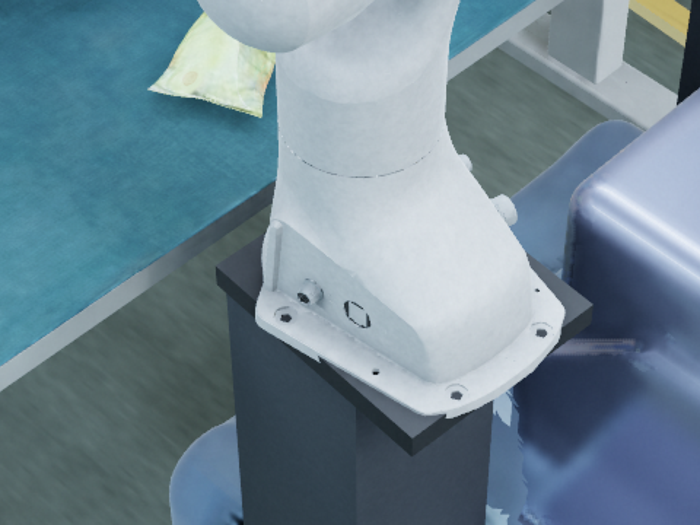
| range to point (362, 403) | 1.50 meters |
| point (318, 222) camera depth | 1.48 meters |
| point (185, 48) range from camera | 1.70 meters |
| depth of point (464, 484) | 1.75 meters |
| distance from camera to point (343, 150) | 1.42 meters |
| distance from camera to point (452, 296) | 1.47 meters |
| distance from camera to point (366, 299) | 1.48 meters |
